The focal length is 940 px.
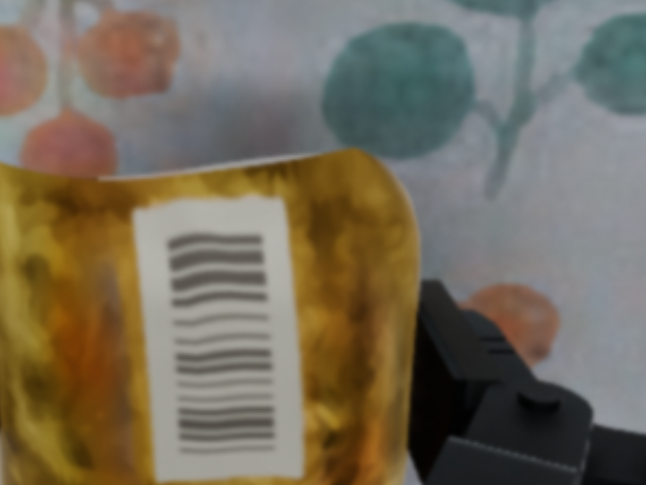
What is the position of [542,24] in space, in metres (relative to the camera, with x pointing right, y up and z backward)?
(0.045, 0.045, -0.202)

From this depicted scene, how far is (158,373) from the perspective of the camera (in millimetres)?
130

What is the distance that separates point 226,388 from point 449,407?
30 mm

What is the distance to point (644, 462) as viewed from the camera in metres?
0.12

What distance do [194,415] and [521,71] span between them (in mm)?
111

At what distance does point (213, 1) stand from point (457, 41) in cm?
5.2

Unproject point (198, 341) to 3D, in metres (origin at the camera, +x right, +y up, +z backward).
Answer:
(-0.017, -0.014, -0.130)

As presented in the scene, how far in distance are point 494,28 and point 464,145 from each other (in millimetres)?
25

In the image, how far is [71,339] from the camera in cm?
12.9

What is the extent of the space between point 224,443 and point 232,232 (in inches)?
1.22

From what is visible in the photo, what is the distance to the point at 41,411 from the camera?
5.23 inches

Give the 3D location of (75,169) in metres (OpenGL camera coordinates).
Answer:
(-0.054, 0.016, -0.200)

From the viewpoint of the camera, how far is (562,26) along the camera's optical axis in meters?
0.20

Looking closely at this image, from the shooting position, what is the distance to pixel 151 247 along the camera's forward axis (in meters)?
0.13

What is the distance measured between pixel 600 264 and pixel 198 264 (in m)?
0.12

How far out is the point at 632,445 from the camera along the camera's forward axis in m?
0.12

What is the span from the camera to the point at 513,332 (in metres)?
0.23

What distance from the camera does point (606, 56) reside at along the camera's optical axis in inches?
8.11
